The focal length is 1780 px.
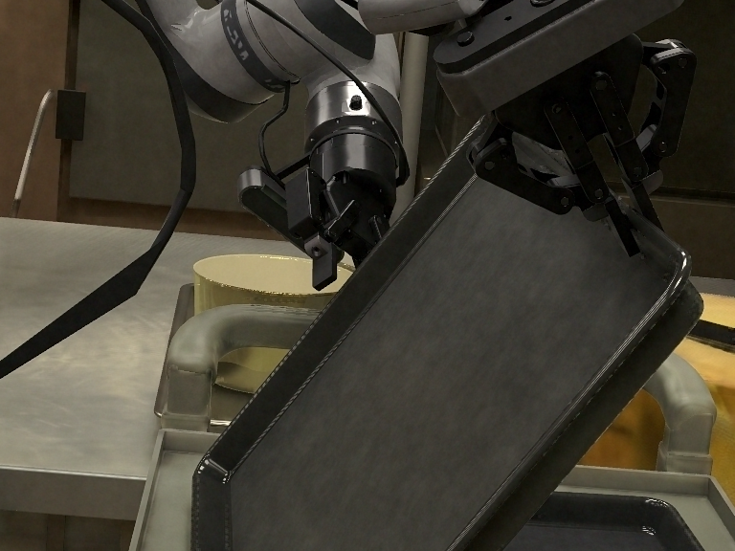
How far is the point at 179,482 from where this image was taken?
1509mm

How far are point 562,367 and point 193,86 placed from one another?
697mm

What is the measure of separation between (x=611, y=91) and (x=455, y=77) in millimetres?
126

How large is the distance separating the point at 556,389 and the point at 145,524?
540mm

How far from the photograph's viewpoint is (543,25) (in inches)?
32.39

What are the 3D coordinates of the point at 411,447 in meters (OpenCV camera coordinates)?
(0.027, 0.107, 1.114)

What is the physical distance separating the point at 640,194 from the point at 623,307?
2.43 inches

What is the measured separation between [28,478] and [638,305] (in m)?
0.93

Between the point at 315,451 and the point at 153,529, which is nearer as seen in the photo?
the point at 315,451

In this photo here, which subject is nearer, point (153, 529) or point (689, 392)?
point (153, 529)

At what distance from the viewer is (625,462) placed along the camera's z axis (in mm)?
1812

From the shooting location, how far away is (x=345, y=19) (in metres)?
1.55

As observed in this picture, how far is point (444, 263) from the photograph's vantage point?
133.5cm

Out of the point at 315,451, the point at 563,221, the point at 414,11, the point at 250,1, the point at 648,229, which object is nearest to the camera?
the point at 414,11

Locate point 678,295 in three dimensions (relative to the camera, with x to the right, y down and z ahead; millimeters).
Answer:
(148, 9, 849)

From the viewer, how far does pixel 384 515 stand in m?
1.07

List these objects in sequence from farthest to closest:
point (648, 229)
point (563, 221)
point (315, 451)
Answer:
point (315, 451) > point (563, 221) > point (648, 229)

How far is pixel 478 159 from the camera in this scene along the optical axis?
932 millimetres

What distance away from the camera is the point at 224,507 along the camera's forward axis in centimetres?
140.1

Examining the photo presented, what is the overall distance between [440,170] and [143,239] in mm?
1444

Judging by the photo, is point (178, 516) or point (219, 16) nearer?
point (178, 516)

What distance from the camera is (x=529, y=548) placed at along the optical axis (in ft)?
4.72

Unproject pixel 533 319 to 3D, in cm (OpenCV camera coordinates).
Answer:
(10.0, 2.7, 107.5)
